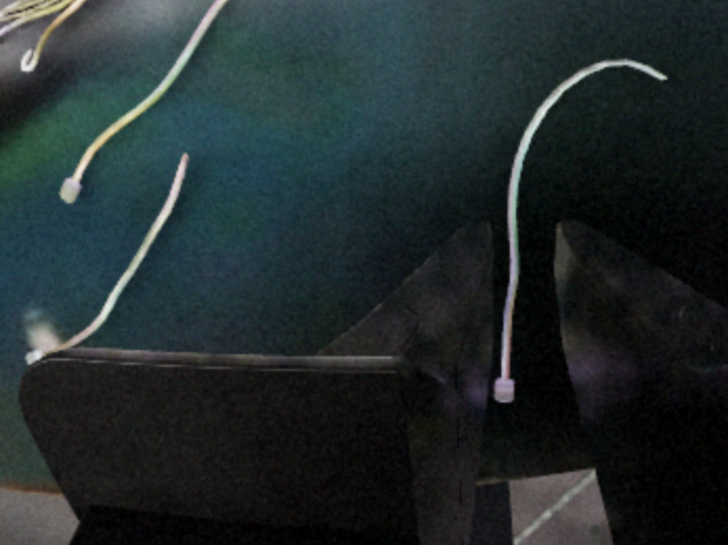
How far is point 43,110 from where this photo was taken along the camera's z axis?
12.7 cm

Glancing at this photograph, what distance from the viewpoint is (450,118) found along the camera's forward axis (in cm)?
11.6

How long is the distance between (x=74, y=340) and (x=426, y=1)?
10.8 cm

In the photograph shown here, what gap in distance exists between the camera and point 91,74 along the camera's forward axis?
0.400 ft

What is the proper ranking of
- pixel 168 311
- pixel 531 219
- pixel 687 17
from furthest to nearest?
1. pixel 168 311
2. pixel 531 219
3. pixel 687 17

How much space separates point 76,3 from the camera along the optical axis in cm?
11.2

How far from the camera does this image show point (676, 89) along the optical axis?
0.106 meters

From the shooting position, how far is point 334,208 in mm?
126

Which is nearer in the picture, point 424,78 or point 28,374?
point 28,374

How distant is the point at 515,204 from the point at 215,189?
0.058 metres

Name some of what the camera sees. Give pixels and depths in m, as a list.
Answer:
- white wire (506,393): 0.134 m

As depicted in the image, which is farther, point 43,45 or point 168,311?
point 168,311

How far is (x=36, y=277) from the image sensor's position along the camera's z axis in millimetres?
144

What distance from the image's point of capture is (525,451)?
14.5 cm

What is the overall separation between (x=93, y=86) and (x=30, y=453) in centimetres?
10.8

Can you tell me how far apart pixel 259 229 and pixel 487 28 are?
0.058m

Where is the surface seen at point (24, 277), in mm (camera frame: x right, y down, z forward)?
(-81, 2, 145)

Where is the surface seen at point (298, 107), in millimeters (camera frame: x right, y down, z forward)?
(-12, -30, 119)
